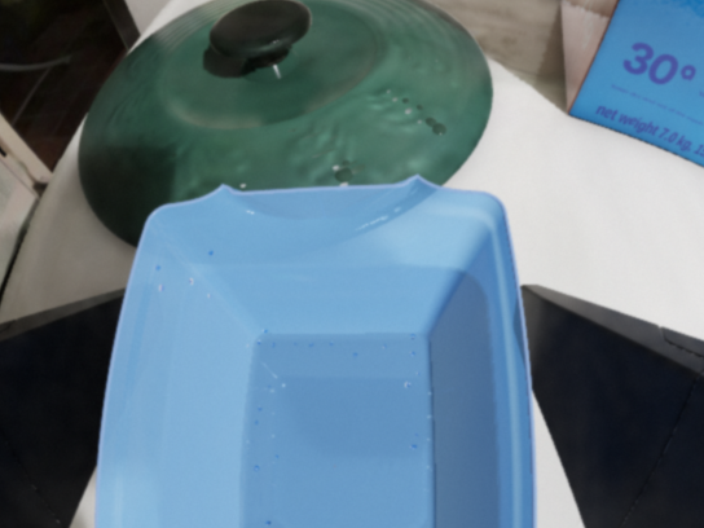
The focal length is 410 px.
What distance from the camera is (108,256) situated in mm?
169

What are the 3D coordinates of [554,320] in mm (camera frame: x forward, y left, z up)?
(64, -35, -10)

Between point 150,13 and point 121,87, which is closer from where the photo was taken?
point 121,87

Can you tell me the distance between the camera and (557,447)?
61 mm

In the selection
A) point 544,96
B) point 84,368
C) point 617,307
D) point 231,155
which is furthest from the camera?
point 544,96

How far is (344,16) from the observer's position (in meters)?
0.218

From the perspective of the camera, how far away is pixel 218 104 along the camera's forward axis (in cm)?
19.6

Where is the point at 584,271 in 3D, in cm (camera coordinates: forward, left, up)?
(15.0, -9.6, -0.3)

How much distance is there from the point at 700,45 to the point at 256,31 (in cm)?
20.9

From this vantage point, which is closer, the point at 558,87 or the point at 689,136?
the point at 689,136

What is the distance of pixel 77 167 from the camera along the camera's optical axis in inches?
7.71

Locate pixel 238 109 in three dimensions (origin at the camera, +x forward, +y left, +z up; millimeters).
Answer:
(192, 58, 78)

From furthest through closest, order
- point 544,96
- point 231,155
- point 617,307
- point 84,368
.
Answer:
point 544,96 > point 231,155 > point 617,307 > point 84,368

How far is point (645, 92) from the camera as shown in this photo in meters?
0.153

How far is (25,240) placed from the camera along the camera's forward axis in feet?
0.581

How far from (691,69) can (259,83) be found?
21.8cm

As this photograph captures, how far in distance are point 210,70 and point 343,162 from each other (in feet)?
0.377

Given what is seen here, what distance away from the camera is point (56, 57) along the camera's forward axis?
1188 mm

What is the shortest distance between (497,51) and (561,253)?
140 millimetres

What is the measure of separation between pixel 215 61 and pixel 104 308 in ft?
0.651

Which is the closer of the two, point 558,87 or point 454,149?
point 454,149

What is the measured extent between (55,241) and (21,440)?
0.172m

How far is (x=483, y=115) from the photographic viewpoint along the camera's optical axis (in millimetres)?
183
